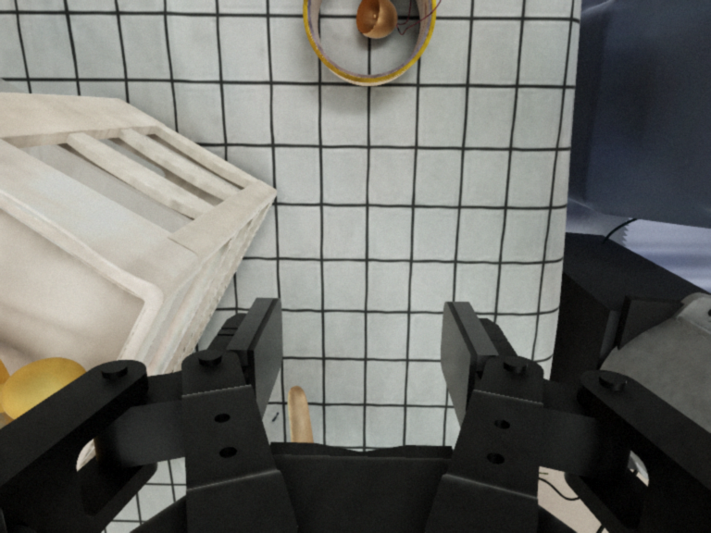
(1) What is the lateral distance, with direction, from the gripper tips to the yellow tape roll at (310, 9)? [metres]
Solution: left: 0.035 m
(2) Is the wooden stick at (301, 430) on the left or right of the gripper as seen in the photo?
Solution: left
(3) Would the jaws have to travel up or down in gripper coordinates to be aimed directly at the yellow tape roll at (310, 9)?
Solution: up
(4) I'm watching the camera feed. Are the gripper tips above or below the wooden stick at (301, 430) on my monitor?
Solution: above
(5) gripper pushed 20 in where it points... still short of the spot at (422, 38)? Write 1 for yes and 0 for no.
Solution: 0
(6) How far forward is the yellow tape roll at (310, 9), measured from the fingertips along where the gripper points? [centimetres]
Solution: about 23.4 cm
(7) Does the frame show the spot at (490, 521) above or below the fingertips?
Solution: below
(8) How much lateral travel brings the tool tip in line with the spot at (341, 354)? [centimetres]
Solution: left: 2.0 cm
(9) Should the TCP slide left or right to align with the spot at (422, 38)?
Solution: right
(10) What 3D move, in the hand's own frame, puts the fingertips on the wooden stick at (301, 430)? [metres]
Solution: left: 0.038 m / down: 0.129 m / forward: 0.135 m
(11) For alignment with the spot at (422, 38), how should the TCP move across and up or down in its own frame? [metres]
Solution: right: 0.039 m / up: 0.106 m
